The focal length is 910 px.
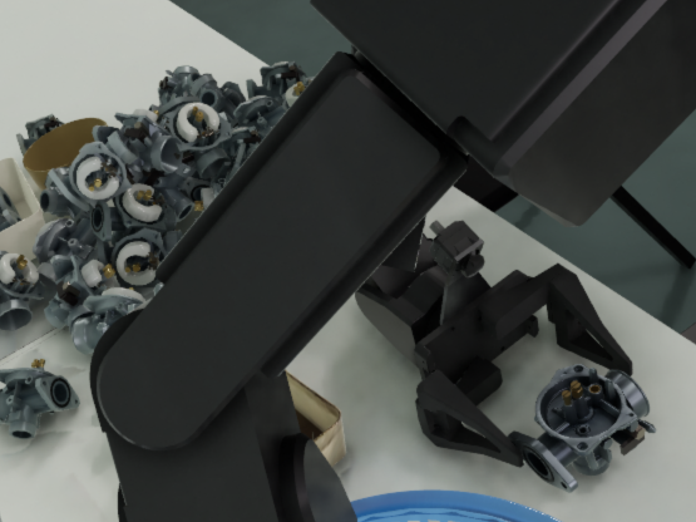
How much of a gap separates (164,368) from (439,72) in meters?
0.135

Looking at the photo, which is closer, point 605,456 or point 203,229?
point 203,229

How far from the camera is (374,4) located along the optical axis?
0.284m

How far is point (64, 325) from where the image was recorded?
88.9cm

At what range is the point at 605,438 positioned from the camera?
1.837 ft

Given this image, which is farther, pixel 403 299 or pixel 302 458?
pixel 403 299

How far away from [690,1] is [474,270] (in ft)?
1.179

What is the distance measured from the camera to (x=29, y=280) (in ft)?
3.002

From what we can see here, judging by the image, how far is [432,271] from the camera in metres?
0.683

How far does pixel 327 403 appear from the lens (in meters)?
0.649

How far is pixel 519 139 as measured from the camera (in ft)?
0.839

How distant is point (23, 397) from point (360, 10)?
1.984 feet

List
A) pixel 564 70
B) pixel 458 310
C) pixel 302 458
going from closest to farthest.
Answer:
1. pixel 564 70
2. pixel 302 458
3. pixel 458 310

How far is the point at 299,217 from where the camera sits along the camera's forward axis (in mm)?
294

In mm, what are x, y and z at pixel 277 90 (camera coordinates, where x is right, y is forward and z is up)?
(-84, 1083, 202)

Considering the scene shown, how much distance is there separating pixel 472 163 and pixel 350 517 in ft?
3.596

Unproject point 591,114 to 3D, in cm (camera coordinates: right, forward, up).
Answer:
(7.0, 26.5, 4.2)
